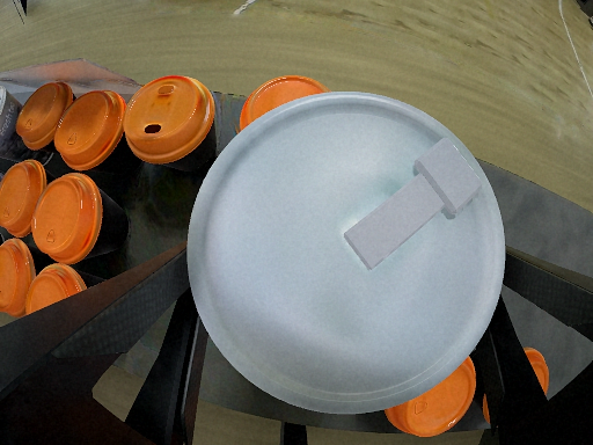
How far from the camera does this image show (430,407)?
178 millimetres

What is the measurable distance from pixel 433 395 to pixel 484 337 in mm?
161

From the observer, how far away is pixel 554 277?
45 millimetres

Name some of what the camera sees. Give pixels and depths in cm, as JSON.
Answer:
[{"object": "black cup", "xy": [110, 225], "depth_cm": 24.1}]

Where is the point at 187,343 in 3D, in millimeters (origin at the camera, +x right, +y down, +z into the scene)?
(-29, 32, 67)

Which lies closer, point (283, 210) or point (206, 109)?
point (283, 210)

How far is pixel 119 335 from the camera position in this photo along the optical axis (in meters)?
0.038

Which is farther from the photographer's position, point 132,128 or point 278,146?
point 132,128

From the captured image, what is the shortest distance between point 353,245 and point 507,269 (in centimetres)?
4.6

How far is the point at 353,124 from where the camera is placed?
66 mm

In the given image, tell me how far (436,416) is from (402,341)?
7.84 inches

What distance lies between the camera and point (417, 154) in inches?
2.55

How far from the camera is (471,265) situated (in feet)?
0.199

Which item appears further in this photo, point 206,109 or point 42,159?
point 42,159

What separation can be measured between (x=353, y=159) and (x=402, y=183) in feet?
0.042

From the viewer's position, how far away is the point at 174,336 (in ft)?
0.224

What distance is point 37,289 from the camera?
0.190 metres

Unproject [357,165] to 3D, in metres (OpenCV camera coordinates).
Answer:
(0.014, -0.013, 0.064)
